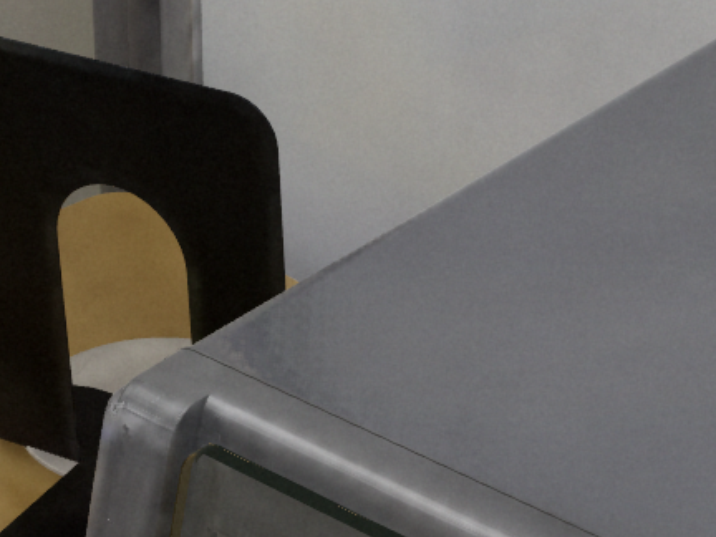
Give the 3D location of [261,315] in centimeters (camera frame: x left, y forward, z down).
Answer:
(1.8, 50.8, 0.9)

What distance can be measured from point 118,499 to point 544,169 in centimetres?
11.8

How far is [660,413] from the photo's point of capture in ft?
1.552

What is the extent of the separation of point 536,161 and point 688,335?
7.4cm

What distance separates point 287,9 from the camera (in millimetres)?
1029

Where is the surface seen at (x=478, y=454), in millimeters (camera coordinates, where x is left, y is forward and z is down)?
(-20, 465, 31)

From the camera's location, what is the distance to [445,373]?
0.488 m

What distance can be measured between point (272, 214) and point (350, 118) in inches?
8.64

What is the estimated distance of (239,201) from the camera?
2.662 feet

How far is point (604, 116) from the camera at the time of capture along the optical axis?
571mm

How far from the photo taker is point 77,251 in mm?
1030

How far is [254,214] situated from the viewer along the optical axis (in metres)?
0.811

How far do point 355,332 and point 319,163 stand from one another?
0.546 m

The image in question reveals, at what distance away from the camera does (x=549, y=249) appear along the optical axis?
524 millimetres

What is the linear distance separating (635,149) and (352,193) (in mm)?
482

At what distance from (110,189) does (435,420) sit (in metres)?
0.656

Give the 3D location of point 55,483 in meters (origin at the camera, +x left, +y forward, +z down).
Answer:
(0.099, 0.893, 0.070)

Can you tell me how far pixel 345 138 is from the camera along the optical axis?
102.8 centimetres
